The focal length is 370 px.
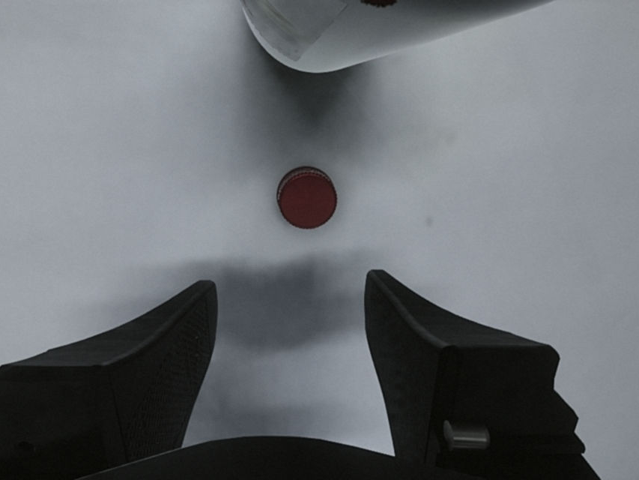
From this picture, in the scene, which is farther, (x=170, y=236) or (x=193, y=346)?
(x=170, y=236)

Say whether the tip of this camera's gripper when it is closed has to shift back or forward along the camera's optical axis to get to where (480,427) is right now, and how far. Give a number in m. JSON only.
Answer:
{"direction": "back", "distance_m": 0.069}

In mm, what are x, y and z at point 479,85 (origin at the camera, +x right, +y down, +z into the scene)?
(78, -76, 186)

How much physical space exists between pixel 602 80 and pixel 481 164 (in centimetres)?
6.9

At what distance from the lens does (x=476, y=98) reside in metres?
0.19

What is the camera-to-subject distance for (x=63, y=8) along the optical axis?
15.2 cm

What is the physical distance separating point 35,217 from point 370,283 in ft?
0.56

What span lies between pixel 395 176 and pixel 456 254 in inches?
2.42

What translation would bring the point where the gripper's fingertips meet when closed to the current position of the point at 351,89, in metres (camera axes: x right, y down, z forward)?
(0.025, -0.095, 0.047)

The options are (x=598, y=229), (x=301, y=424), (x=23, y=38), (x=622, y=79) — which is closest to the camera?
(x=23, y=38)

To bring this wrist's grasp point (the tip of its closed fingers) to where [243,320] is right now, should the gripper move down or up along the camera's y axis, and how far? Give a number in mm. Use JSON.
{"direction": "down", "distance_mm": 24}

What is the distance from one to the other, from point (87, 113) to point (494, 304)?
0.808 feet

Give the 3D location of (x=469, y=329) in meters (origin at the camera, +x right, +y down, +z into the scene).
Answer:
(0.031, 0.018, 0.078)

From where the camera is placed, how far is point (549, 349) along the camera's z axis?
62 millimetres

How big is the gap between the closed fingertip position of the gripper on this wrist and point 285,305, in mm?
87

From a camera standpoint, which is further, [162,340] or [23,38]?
[23,38]

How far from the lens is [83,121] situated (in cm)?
16.9

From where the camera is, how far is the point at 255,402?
0.792ft

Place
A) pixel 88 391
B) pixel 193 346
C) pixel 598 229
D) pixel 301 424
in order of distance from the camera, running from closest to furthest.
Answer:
pixel 88 391
pixel 193 346
pixel 598 229
pixel 301 424

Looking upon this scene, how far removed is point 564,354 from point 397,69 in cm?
21.8

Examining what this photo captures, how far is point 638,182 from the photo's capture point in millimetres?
217

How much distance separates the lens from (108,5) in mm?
154

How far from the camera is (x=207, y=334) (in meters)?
0.12

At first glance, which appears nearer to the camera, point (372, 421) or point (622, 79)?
point (622, 79)

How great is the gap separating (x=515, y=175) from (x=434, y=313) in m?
0.15

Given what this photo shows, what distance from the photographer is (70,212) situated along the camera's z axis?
0.599ft

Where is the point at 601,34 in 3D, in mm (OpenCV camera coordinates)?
(135, -98, 185)
